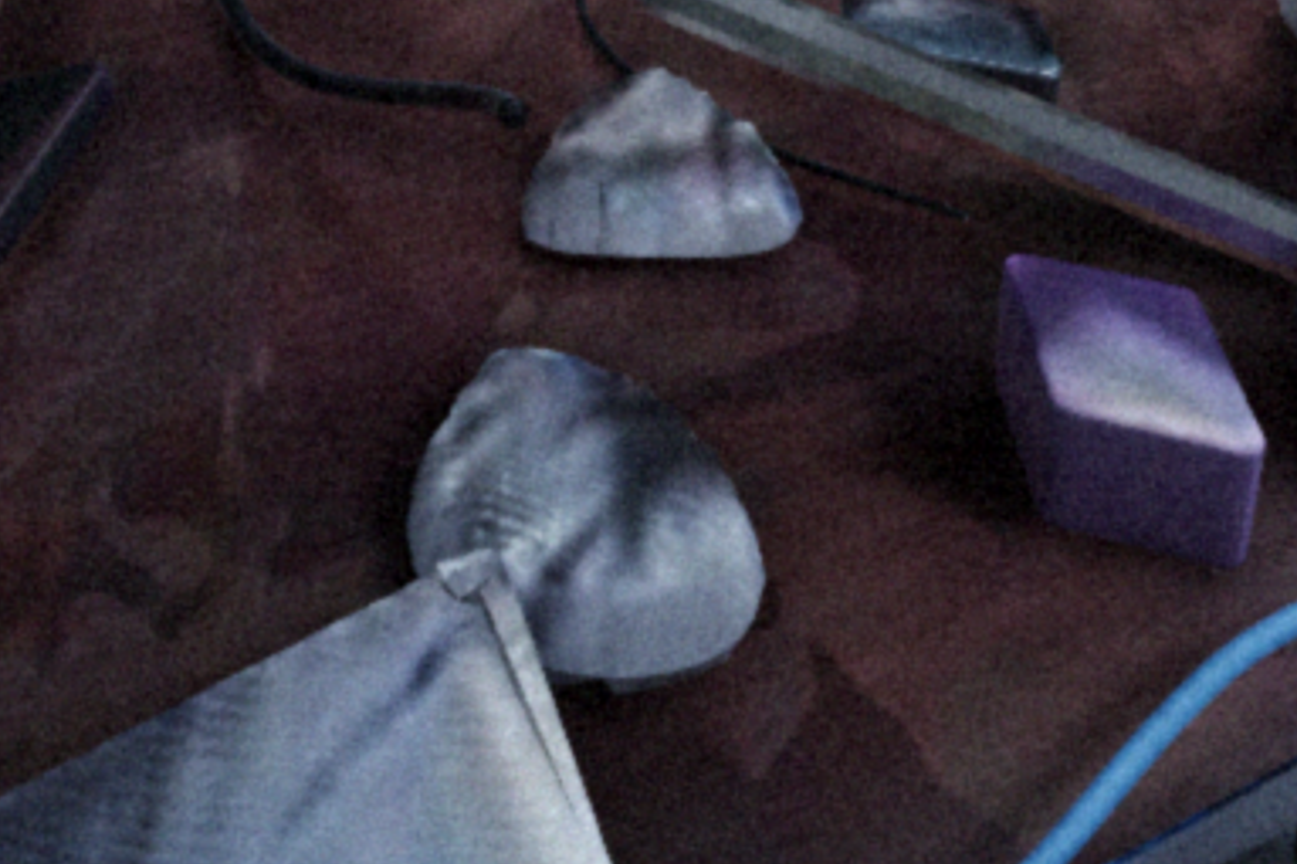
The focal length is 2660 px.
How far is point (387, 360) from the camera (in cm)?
58.3
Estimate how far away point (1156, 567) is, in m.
0.54
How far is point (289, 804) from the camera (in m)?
0.47
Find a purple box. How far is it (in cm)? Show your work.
Pixel: (1071, 350)
Edges: (1097, 535), (1152, 281)
Size in the image = sqrt((1152 - 1097)**2 + (535 - 281)**2) = 260 px
True size ~ 5.2 cm
Distance from the camera = focal length * true size / size in the image = 2660 * 5.2 / 260 = 53.2 cm
